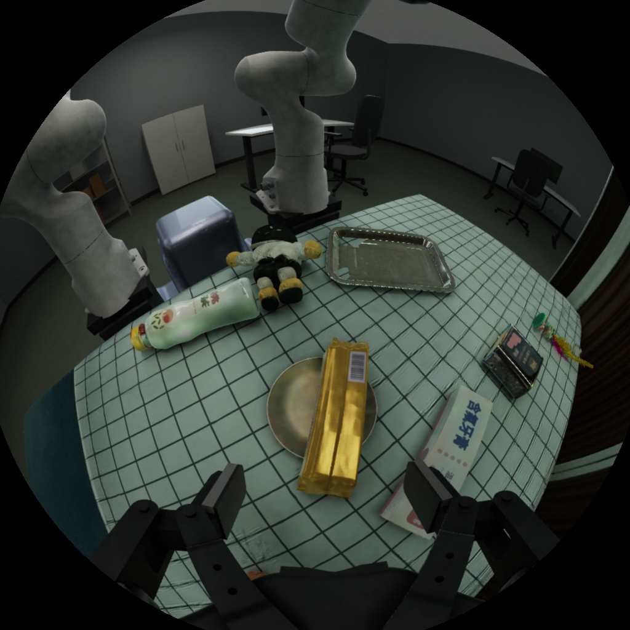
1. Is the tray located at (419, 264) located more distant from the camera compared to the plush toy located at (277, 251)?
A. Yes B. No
A
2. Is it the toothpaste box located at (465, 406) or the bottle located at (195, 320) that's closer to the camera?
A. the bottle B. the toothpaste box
B
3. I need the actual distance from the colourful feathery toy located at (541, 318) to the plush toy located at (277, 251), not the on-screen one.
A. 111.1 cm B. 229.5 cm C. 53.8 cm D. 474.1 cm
C
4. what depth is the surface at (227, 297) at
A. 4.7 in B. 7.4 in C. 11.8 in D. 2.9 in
C
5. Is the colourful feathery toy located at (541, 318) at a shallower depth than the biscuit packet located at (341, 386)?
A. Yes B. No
B
